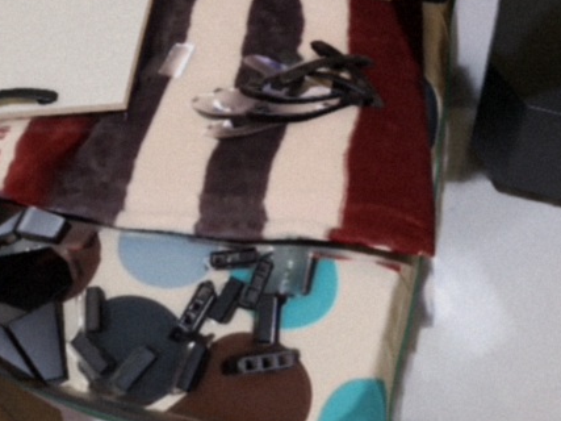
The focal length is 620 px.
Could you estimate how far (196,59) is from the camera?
2.156ft

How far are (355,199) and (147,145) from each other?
214 millimetres

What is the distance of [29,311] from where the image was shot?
0.558 metres

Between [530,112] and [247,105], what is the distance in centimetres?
37.7

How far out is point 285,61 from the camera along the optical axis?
2.140ft

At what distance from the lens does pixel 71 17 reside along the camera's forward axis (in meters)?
0.704

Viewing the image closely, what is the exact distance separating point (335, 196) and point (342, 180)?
0.054 feet

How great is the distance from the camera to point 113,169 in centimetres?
59.9

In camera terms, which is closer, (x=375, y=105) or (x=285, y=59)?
(x=375, y=105)

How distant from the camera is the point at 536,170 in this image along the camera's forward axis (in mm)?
857

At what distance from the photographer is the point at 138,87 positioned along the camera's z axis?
0.656 metres

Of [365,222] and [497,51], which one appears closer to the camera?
[365,222]

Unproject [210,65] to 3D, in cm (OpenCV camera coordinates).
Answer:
(-7.7, -15.6, 65.4)

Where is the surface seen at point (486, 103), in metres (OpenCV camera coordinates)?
(0.296, -0.151, 0.843)

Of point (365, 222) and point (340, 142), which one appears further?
point (340, 142)

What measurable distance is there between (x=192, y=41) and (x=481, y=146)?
496 millimetres

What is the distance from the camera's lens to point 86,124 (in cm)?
64.0

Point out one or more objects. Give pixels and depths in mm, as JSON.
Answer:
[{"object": "striped fleece blanket", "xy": [181, 128], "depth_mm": 620}, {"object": "white flat panel", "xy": [104, 13], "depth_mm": 698}]
